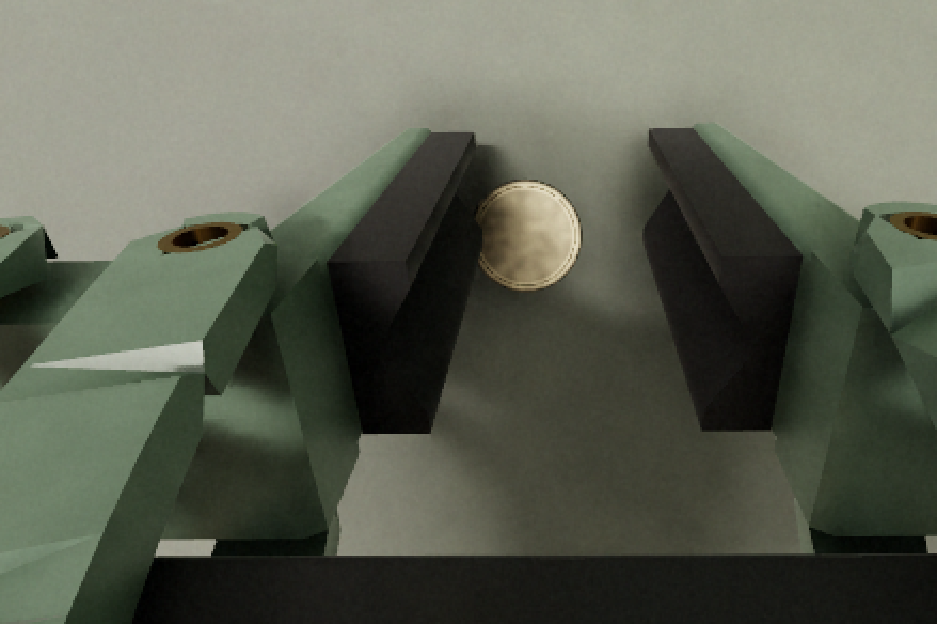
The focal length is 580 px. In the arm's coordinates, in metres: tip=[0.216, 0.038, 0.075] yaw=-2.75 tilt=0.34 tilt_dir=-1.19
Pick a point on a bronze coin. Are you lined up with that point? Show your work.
Bronze coin: at (536, 259)
Where the gripper would land: (561, 190)
Gap right in the image ≈ -0.004 m
Gap up in the image ≈ -0.013 m
Image right, in the arm's axes = (cos(yaw), sin(yaw)) = (cos(-2.75), sin(-2.75)) = (-0.924, -0.382)
Image up, in the arm's axes = (-sin(yaw), cos(yaw)) = (0.382, -0.924)
Move = gap right × image right + gap up × image up = -0.004 × (-0.924, -0.382) + (-0.013) × (0.382, -0.924) = (-0.001, 0.014) m
Goal = tip + move = (0.216, 0.038) + (-0.001, 0.014) = (0.215, 0.052) m
Length of the move = √((-0.001)² + 0.014²) = 0.014 m
Lined up (within 0.02 m)? 0.014 < 0.02, so yes
